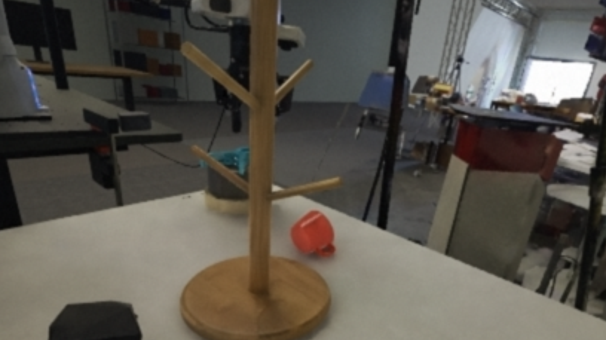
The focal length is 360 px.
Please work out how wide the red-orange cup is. around 5.8 cm
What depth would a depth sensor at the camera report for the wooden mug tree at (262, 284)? around 40.1 cm
